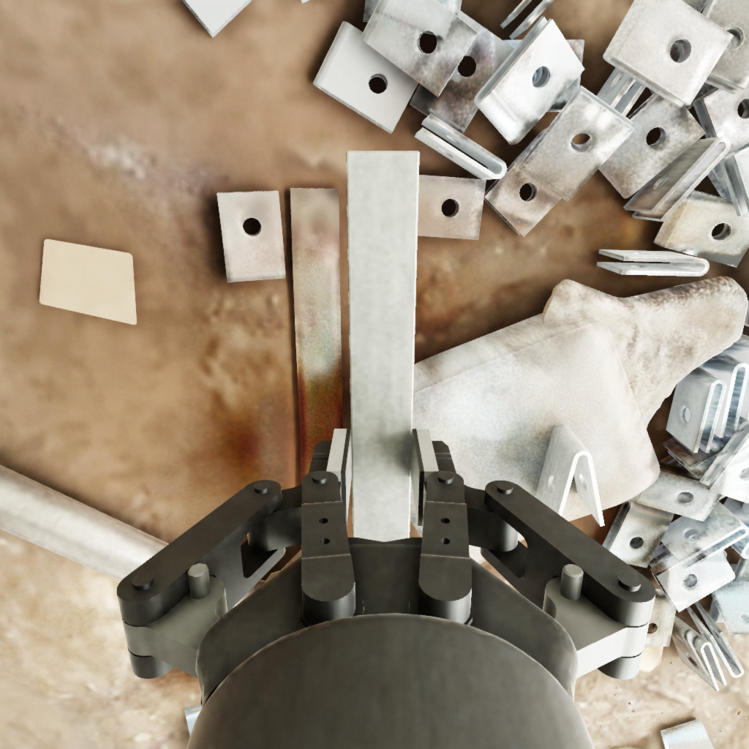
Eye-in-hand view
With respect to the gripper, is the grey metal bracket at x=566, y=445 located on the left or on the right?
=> Right.
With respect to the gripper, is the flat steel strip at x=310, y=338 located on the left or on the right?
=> Left.
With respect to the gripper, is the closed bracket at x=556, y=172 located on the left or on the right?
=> Right.
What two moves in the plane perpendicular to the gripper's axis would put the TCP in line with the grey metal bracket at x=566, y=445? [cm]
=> 8.7 centimetres to the right, 1.2 centimetres down.
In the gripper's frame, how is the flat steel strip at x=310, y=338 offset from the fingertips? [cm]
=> 3.7 centimetres to the left, 2.5 centimetres up, 8.7 centimetres forward.
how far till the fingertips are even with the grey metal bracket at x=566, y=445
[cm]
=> 3.4 centimetres.
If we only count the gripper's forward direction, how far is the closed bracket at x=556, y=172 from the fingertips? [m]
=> 0.077 metres.
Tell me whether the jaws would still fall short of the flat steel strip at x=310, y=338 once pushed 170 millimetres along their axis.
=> Nope.
